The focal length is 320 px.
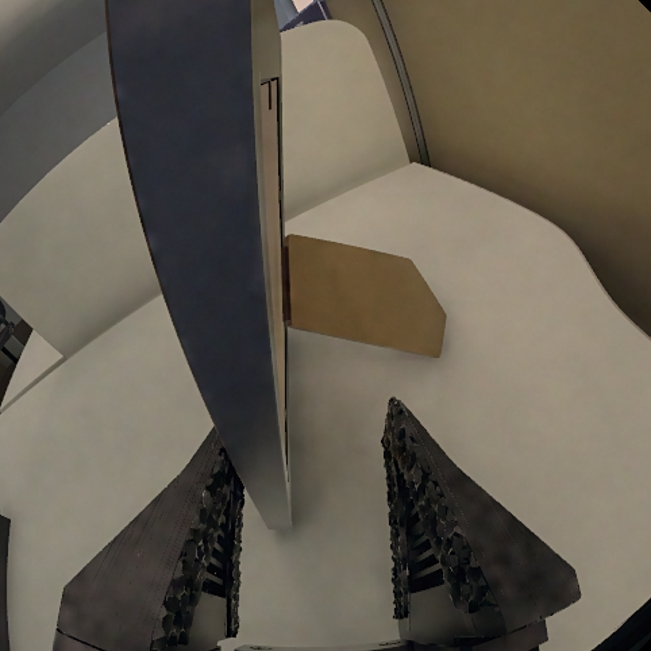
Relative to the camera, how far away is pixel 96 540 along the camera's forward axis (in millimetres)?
157

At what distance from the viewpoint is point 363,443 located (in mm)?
164

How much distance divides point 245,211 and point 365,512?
0.500 ft

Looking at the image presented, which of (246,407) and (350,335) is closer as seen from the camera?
(246,407)

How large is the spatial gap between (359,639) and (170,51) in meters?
0.181

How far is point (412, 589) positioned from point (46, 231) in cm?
42.4

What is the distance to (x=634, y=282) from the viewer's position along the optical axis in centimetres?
18.4

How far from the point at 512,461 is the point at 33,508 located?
0.405 meters

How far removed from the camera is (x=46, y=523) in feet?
0.573

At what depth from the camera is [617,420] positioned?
116 millimetres

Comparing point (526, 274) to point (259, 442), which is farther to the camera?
point (526, 274)

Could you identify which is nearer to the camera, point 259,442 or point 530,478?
point 259,442

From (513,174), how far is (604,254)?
0.120 meters

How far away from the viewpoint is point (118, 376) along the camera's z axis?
28.1cm

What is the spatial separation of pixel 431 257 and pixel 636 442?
0.197 meters

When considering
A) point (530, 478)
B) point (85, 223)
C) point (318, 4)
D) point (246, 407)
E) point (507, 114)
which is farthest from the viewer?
point (318, 4)

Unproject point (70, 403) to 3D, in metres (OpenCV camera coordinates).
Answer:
(-0.291, 0.091, 0.281)

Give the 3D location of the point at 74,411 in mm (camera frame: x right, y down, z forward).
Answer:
(-272, 95, 268)

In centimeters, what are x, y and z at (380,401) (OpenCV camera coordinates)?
(3.1, 4.3, 17.8)

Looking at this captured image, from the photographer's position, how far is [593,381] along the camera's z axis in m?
0.135

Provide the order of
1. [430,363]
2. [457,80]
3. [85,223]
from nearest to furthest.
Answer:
[430,363]
[457,80]
[85,223]

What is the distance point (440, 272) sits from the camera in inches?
9.09

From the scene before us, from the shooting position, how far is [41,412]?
293mm
